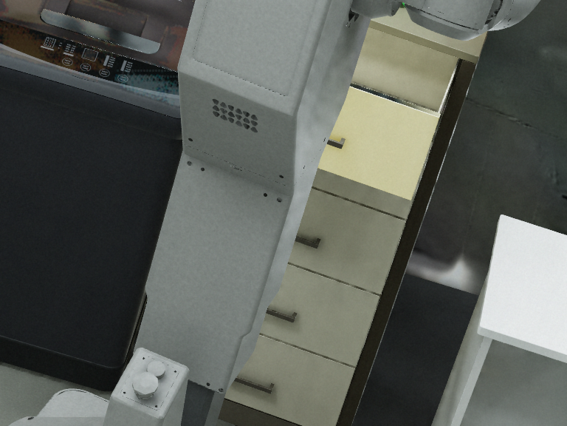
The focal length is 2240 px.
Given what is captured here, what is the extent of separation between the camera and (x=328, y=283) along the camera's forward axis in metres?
4.241

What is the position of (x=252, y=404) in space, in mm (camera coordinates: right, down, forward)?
(-62, 378, 4407)

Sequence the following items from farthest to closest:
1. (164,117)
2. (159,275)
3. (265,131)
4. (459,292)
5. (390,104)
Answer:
(459,292) > (164,117) > (390,104) > (159,275) > (265,131)

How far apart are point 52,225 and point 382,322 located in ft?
2.141

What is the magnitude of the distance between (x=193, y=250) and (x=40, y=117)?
746 millimetres

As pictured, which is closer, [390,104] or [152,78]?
[390,104]

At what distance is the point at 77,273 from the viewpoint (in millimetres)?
4282

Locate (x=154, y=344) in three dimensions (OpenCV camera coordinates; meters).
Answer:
(-0.207, 0.210, 3.588)

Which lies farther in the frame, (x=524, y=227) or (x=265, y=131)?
(x=524, y=227)

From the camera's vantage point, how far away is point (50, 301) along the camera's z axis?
4.320m

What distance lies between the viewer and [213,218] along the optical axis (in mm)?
3452

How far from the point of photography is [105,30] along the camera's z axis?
4.206 meters

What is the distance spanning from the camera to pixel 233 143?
3307 mm

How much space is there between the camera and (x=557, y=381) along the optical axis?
170.99 inches

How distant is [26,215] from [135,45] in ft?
1.257

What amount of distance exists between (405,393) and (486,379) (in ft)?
1.401

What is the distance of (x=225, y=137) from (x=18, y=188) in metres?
1.000

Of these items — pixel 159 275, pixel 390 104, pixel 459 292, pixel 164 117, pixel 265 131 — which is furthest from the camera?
pixel 459 292

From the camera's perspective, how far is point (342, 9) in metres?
3.163

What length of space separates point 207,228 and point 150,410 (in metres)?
0.301

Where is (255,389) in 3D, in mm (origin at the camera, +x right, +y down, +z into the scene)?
(-56, 346, 4389)

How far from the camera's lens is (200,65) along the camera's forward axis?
315.1 cm
